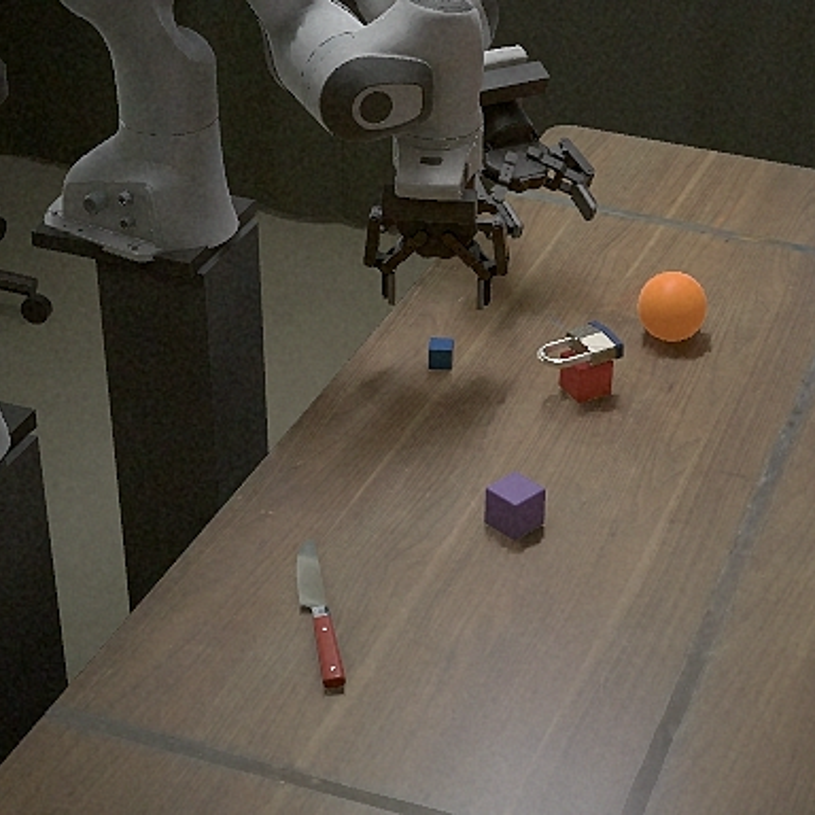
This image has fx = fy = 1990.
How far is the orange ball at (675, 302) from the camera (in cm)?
213.6
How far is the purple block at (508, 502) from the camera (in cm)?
193.0
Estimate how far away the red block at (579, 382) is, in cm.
210.3
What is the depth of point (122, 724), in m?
1.61
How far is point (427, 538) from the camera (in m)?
1.84
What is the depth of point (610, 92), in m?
3.87
